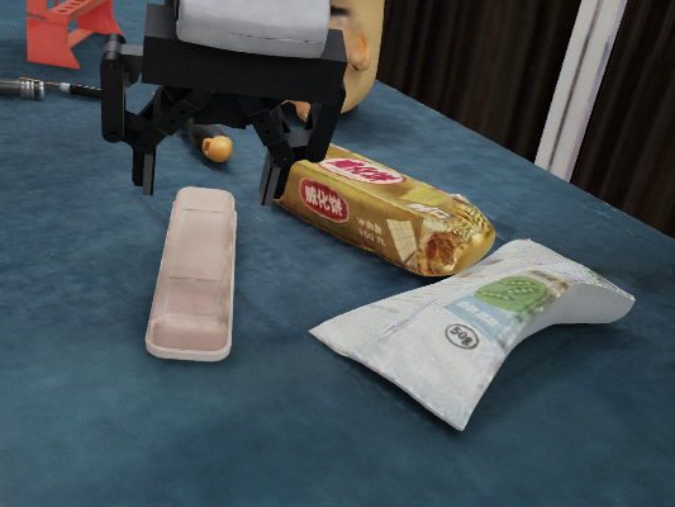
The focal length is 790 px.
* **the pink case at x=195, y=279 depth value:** 48 centimeters
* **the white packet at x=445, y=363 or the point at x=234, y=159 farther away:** the point at x=234, y=159
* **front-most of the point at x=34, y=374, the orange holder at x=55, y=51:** the point at x=34, y=374
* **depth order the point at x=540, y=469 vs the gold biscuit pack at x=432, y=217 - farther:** the gold biscuit pack at x=432, y=217
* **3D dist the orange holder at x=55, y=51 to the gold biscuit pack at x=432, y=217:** 54 centimeters
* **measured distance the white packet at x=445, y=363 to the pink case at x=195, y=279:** 16 centimeters
